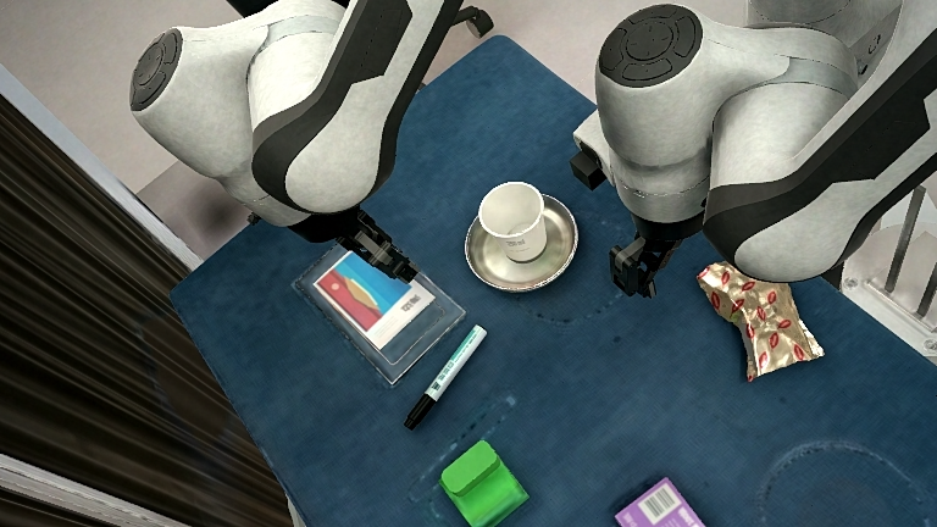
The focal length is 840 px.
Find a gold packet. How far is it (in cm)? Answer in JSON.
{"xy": [768, 314], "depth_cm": 85.9}
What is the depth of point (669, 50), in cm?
54.8
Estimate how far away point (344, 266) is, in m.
1.076
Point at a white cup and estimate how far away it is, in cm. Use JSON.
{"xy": [522, 223], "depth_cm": 102.0}
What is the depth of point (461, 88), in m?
1.171
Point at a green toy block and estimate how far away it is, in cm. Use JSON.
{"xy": [469, 475], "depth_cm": 84.2}
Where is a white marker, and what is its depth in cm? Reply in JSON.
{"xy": [476, 332], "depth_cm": 96.2}
